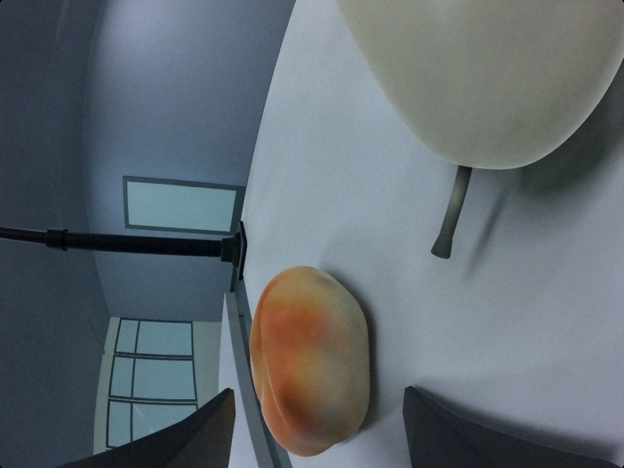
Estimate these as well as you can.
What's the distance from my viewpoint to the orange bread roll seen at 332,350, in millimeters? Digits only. 95
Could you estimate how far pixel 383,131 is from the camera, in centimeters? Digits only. 11.2
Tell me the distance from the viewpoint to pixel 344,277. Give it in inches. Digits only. 5.3
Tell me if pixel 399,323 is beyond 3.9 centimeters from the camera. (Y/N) Y
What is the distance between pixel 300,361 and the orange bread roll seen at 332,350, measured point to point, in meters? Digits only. 0.013
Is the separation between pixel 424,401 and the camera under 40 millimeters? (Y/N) N
